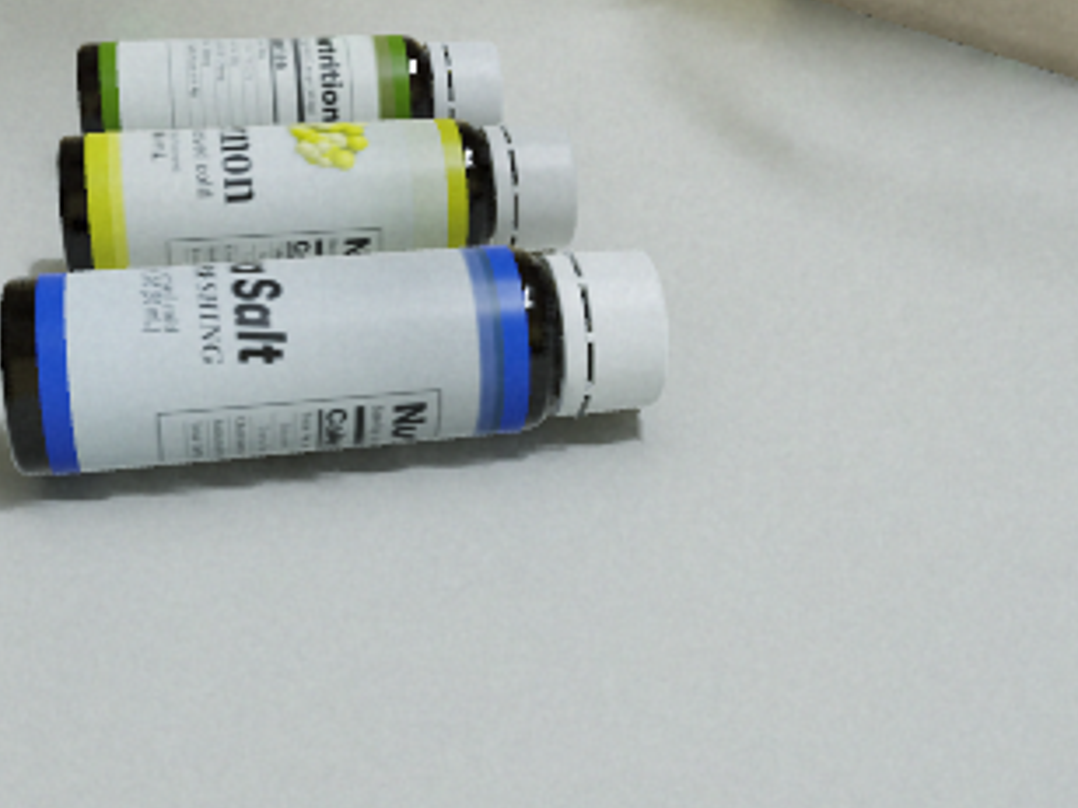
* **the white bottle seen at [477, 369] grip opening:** 2.3 cm
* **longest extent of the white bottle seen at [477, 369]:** 6.4 cm
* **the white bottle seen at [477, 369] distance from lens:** 19.1 cm
